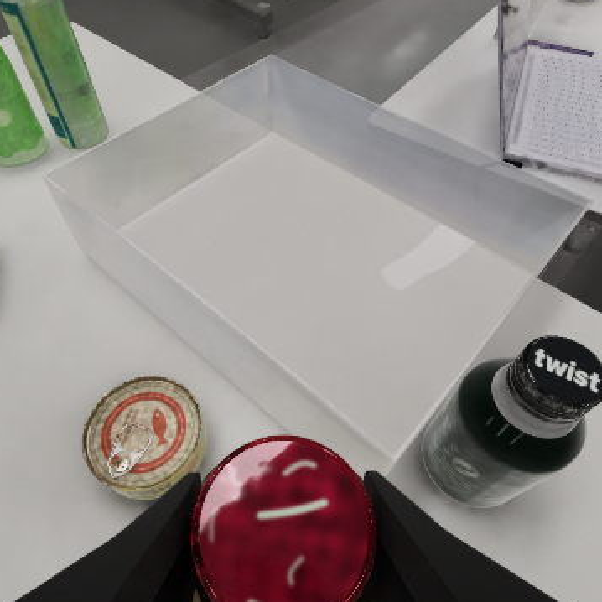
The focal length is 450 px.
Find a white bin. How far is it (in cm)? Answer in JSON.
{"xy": [309, 280], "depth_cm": 39.7}
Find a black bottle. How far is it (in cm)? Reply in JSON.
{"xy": [497, 436], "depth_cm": 22.1}
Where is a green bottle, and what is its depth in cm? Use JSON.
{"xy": [10, 118], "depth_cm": 44.9}
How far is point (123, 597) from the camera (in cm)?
6.1
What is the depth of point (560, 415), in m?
0.20
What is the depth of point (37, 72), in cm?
43.5
